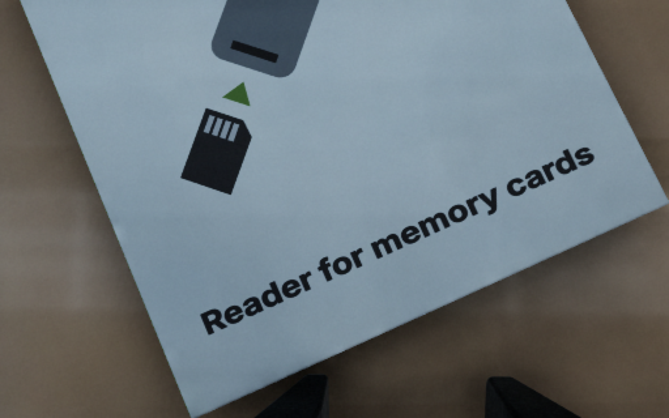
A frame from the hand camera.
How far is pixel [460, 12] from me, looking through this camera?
Around 100 mm
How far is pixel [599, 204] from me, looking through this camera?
Around 97 mm
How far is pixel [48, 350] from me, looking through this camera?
Around 113 mm
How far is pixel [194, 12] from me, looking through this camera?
Around 102 mm
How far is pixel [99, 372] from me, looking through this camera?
Around 112 mm
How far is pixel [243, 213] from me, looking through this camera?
Around 98 mm
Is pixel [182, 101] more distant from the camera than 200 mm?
Nope
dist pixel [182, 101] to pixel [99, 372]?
Around 52 mm
